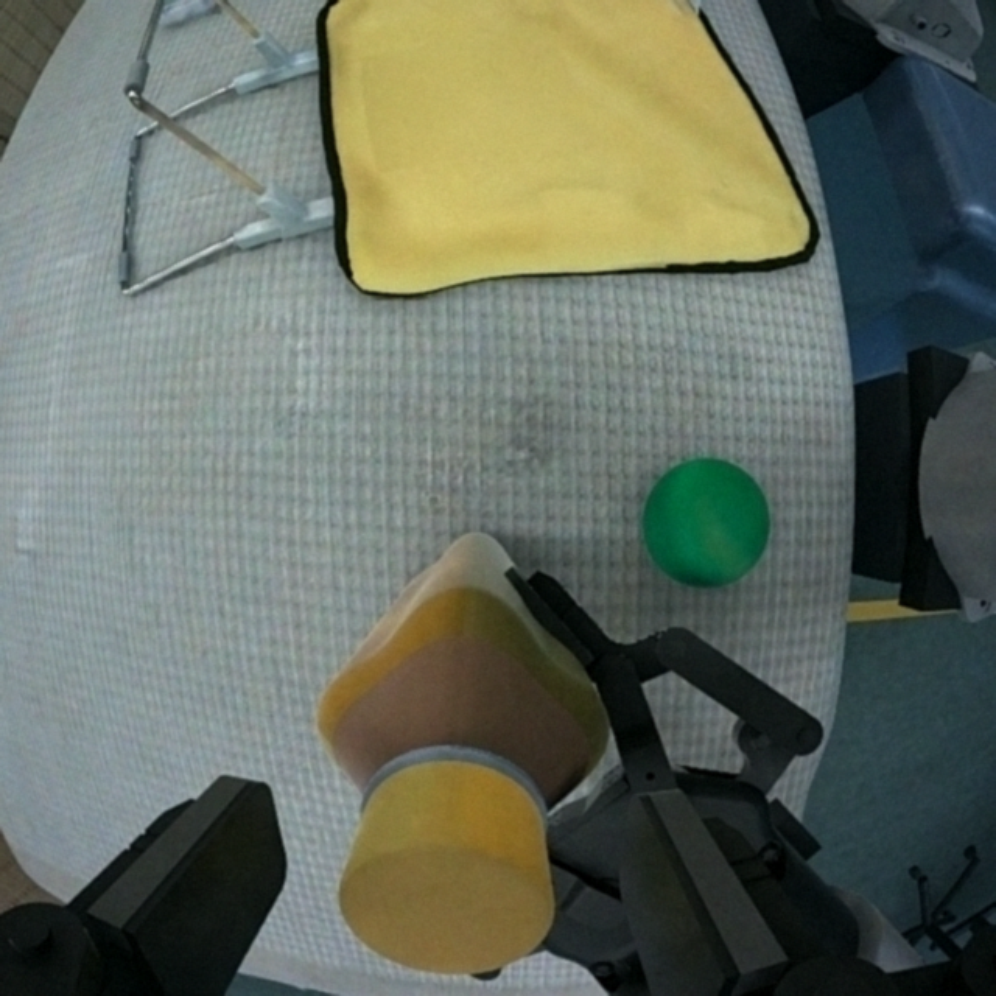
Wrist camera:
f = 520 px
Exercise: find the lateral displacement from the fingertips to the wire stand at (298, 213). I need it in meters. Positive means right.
-0.100

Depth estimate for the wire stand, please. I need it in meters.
0.235

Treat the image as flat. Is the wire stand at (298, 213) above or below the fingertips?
above

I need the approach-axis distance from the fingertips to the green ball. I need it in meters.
0.141

